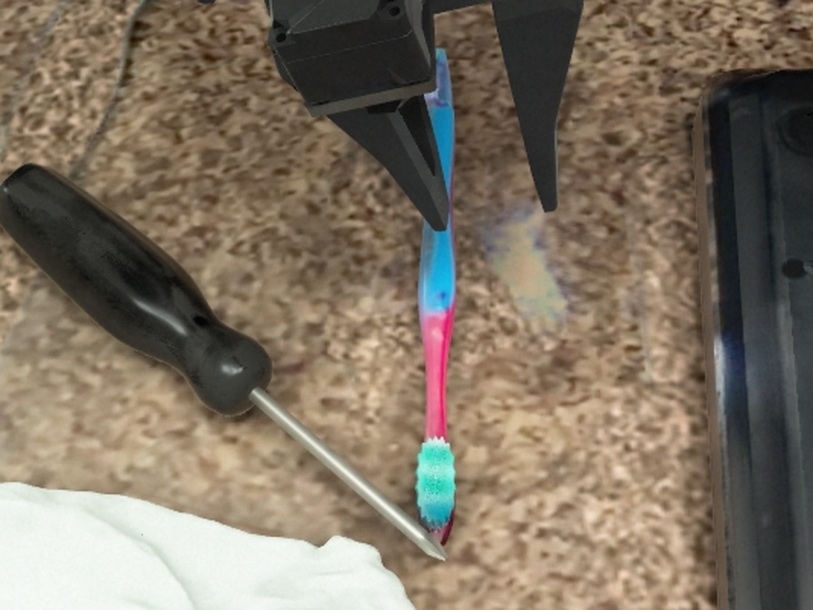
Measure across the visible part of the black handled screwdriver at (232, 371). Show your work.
Actual size ~ 18.4 cm
Endpoints: (3, 180), (443, 547)
Apparent size = sqrt((443 - 3)**2 + (547 - 180)**2) = 573 px
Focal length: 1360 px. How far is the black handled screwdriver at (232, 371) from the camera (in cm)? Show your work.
Distance = focal length * actual size / apparent size = 1360 * 18.4 / 573 = 43.7 cm
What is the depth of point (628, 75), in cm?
47.3
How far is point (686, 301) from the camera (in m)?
0.434
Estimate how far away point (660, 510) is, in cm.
40.5
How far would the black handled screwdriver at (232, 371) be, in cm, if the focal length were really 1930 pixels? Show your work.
Distance = focal length * actual size / apparent size = 1930 * 18.4 / 573 = 62.0 cm
